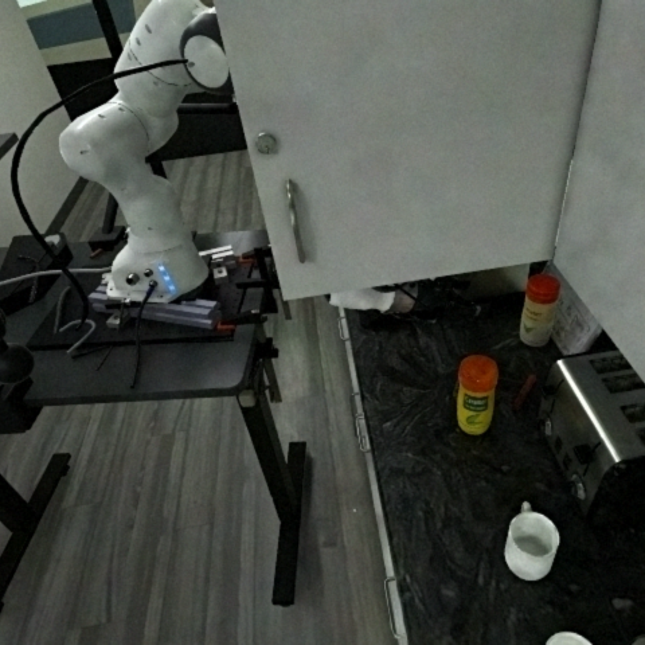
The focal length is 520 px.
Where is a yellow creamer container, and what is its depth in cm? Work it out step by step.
Pixel: (480, 406)
Edge pixels: (457, 407), (492, 413)
Apparent size = sqrt((492 - 457)**2 + (413 - 407)**2) = 36 px
True size ~ 7.1 cm
Distance from the camera = focal length * true size / apparent size = 520 * 7.1 / 36 = 102.6 cm
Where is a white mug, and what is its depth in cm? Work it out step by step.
Pixel: (530, 543)
Edge pixels: (520, 577), (541, 513)
Apparent size = sqrt((541 - 520)**2 + (577 - 513)**2) = 67 px
True size ~ 11.1 cm
Distance from the camera = focal length * true size / apparent size = 520 * 11.1 / 67 = 86.1 cm
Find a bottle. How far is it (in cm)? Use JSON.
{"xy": [535, 332], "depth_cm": 122.8}
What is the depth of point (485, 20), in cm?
54.0
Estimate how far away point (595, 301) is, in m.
0.648
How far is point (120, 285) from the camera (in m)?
1.140
